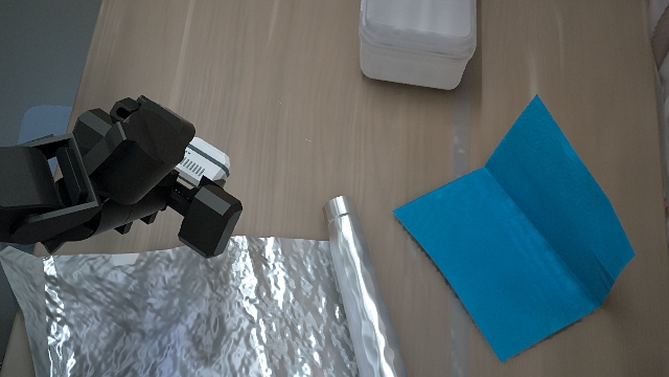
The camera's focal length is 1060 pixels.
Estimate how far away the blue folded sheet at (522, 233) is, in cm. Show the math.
Physical size ≈ 21.7 cm
Edge pixels: (476, 169), (583, 317)
Size in the image = √((583 - 476)² + (317 - 169)²) = 183 px
Distance = focal length · physical size / size in the image = 1060 · 21.7 / 183 = 125.7 cm
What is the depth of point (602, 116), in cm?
136.2
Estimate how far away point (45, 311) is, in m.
1.099
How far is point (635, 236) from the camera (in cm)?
127.3
